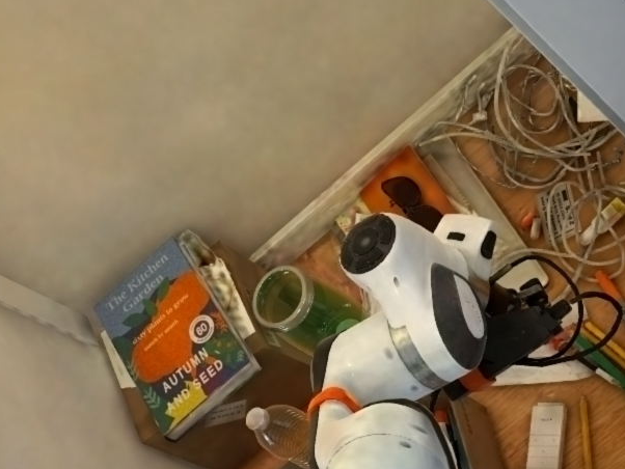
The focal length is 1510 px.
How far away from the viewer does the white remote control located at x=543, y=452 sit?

Roughly 1.84 m from the viewpoint.

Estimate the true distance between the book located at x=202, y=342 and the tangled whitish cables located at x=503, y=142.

That's roughly 0.48 m.

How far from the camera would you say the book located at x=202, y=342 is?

The book located at x=202, y=342 sits about 1.96 m away.

